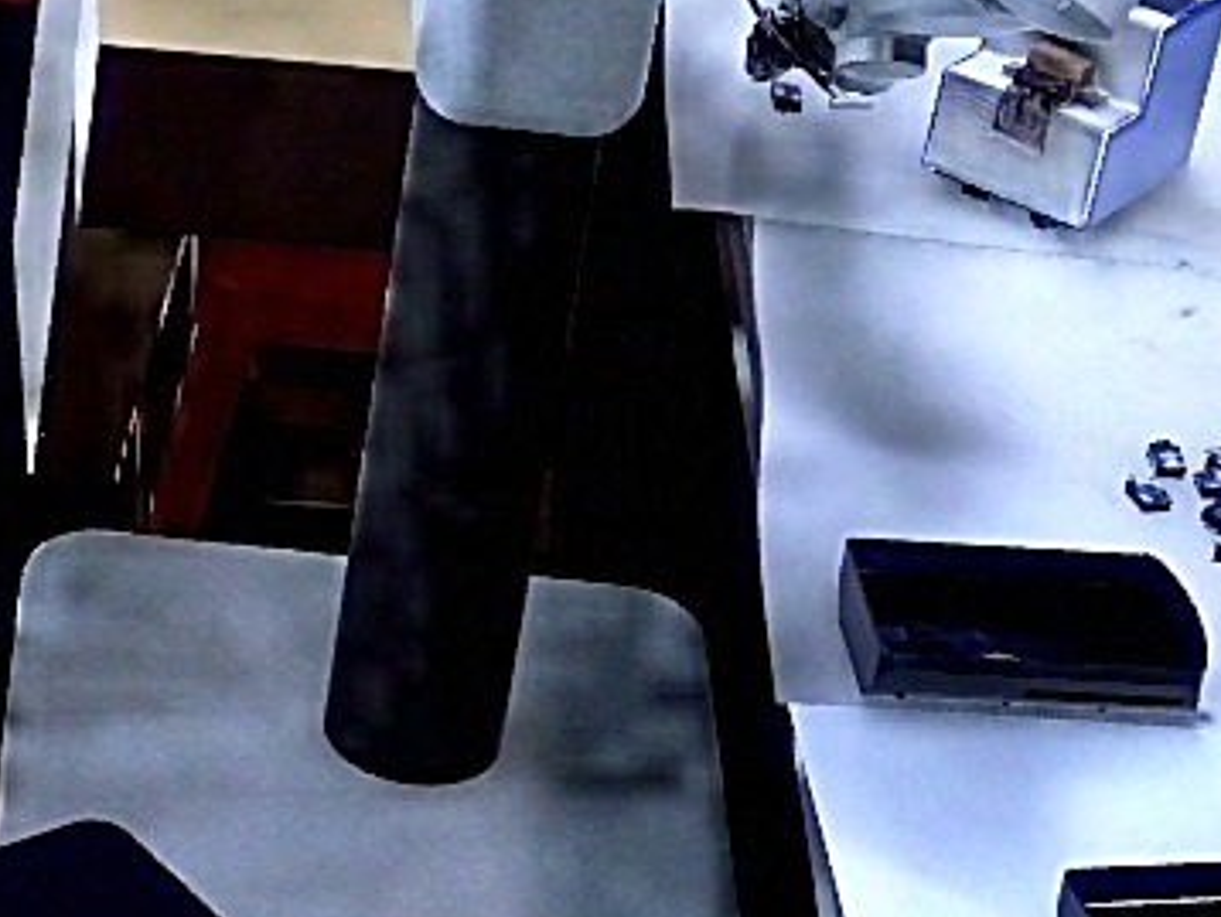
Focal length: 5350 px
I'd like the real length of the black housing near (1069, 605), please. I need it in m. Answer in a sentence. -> In the real world, the longest dimension of the black housing near (1069, 605) is about 0.21 m.
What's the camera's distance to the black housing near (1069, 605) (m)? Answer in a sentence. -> The black housing near (1069, 605) is at a depth of 3.16 m.
